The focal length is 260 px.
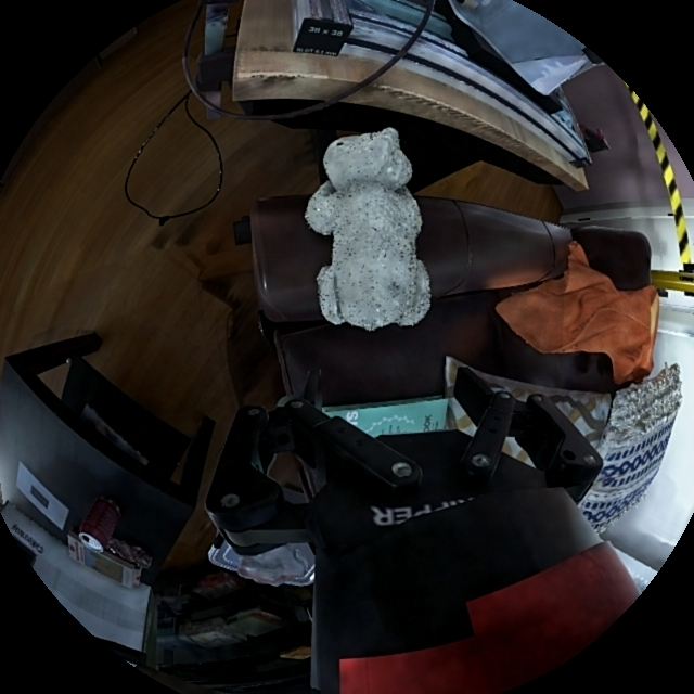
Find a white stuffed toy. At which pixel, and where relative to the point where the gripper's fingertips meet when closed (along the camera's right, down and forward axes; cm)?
[360,174], offset (-1.7, -14.5, -0.5)

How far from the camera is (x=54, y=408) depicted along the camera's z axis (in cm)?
28.6

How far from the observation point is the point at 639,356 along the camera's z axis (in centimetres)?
30.1

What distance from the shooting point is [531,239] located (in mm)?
343

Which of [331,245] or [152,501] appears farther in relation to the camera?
[152,501]

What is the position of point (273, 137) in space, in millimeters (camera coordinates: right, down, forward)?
(-266, -761, 725)

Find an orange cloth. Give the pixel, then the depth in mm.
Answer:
(586,316), 375 mm

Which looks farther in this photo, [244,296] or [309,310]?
[244,296]

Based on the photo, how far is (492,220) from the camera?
0.996 feet

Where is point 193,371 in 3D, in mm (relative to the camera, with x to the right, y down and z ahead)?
(-514, 82, 784)

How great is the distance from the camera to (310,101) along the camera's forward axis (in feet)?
0.53

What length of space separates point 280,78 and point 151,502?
2.222 feet

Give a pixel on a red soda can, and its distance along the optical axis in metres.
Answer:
(110,511), 0.305 metres

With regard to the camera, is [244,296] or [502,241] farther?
[244,296]

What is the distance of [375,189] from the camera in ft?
0.56

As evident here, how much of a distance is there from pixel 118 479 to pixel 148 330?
527 mm

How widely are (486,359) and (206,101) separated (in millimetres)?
669

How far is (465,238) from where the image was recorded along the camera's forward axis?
0.28 metres

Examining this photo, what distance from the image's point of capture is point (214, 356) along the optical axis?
0.80 metres

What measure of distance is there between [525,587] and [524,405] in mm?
115
